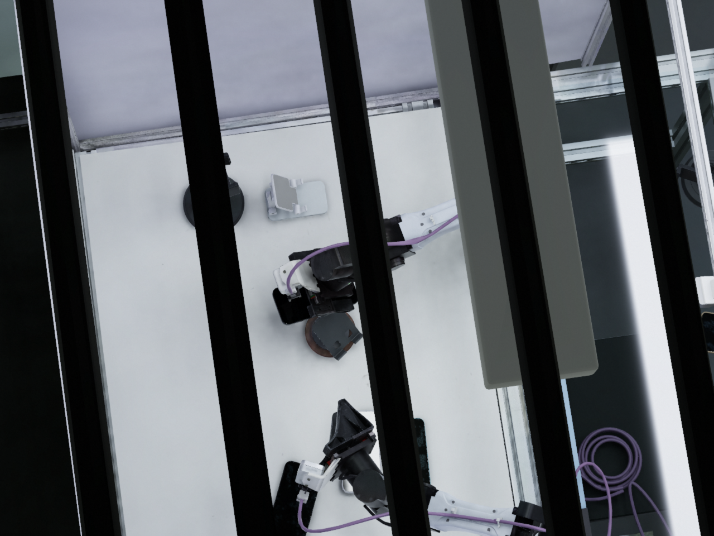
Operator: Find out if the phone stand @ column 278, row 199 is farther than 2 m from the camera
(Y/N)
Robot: Y
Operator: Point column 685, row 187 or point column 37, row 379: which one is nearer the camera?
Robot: Point column 685, row 187, I think.
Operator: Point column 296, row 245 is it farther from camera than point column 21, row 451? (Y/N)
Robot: N
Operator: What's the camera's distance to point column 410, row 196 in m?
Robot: It's roughly 4.69 m from the lens.
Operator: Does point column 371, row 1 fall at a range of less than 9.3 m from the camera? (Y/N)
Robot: Y
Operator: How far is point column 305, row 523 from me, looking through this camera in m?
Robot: Point column 305, row 523 sits about 4.57 m away.
